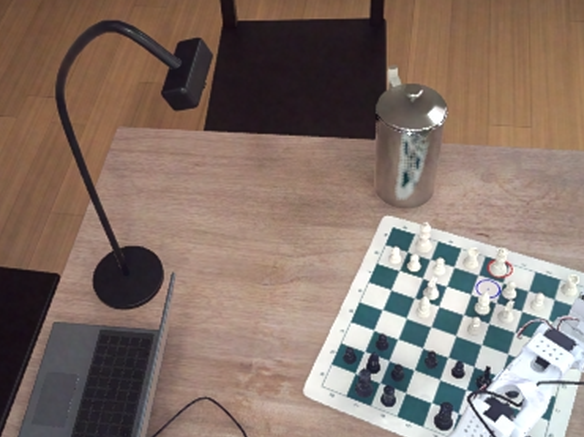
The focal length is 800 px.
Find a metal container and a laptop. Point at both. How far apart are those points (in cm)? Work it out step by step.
Metal container: at (408, 150), depth: about 123.7 cm
Laptop: at (101, 371), depth: about 122.4 cm
Difference across the image: about 57.8 cm
Depth difference = 123.7 - 122.4 = 1.3 cm
Straight-line distance = sqrt(difference across the image^2 + depth difference^2) = sqrt(57.8^2 + 1.3^2) = 57.8 cm
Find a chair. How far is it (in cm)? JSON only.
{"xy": [256, 92], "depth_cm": 195.9}
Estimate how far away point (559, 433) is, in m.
1.095
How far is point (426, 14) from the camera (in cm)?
272.5
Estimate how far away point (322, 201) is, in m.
1.386
